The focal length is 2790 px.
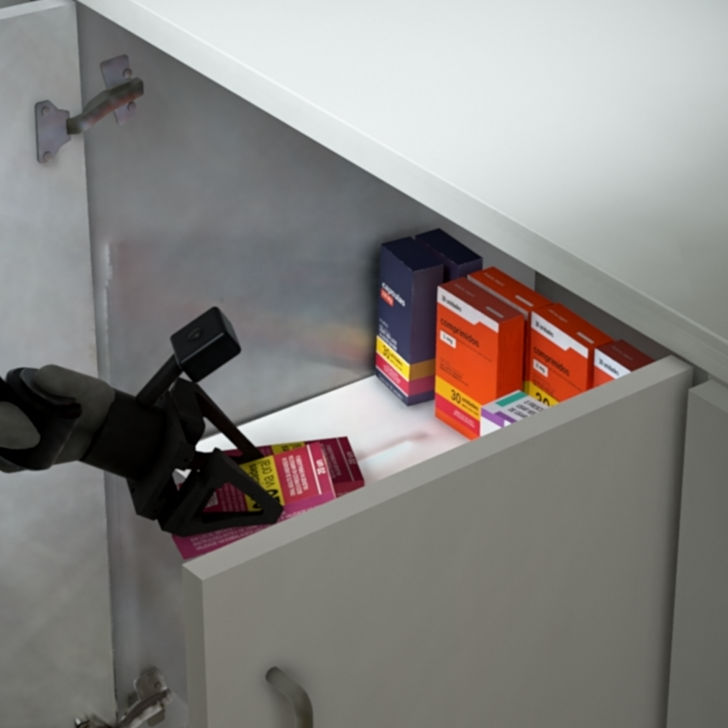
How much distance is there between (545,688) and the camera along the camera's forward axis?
153.8 cm

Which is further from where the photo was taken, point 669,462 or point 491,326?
point 491,326

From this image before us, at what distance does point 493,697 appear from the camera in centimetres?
151.2

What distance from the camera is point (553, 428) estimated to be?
4.766ft

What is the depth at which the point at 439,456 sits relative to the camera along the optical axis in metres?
1.43

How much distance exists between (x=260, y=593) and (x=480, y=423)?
83.4cm

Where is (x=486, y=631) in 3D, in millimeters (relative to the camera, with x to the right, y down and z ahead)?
(65, 142, 1485)

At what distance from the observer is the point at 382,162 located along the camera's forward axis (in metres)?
1.69

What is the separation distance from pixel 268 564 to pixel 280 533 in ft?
0.06

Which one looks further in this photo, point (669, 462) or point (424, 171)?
point (424, 171)

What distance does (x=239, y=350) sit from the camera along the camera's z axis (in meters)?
1.93

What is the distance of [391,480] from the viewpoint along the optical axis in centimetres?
140.8

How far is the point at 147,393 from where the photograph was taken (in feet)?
6.39

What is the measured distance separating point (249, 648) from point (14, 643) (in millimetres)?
828

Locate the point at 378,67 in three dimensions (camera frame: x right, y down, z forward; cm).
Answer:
(0.9, -18.9, 178.1)

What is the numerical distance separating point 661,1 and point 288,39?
0.26m

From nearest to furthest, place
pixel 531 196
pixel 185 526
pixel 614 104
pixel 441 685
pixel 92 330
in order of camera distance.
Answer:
pixel 441 685, pixel 531 196, pixel 614 104, pixel 185 526, pixel 92 330
